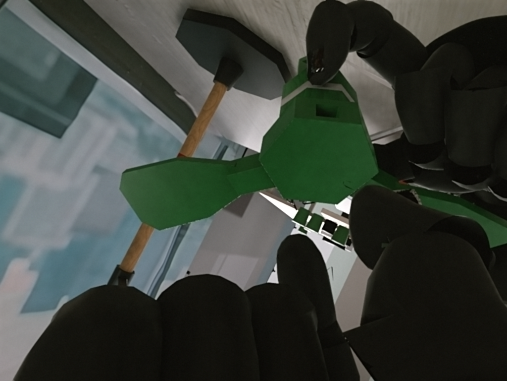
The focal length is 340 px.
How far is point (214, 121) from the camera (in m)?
0.851
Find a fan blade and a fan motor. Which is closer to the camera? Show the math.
Fan blade: pixel (168, 181), depth ≈ 16.7 cm
Fan motor: pixel (317, 130), depth ≈ 12.6 cm
Comparison: 12.6 < 16.7
Answer: fan motor
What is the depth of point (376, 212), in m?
0.085
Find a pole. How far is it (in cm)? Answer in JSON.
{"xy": [231, 50], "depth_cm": 37.7}
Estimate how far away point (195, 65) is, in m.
0.529
